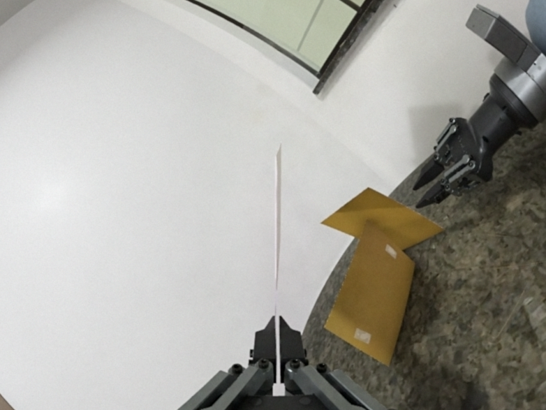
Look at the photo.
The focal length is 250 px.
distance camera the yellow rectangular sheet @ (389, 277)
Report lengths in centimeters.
Close to 34.7 cm.
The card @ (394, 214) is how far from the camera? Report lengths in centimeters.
Close to 36.2 cm.
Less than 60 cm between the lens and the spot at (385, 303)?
Yes
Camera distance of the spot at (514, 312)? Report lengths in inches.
Roughly 6.4 in from the viewpoint.
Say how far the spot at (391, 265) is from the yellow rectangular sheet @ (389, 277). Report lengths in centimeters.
Approximately 2.3 cm.
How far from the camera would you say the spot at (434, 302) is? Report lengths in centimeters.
The camera is 29.0 cm from the spot at (434, 302).
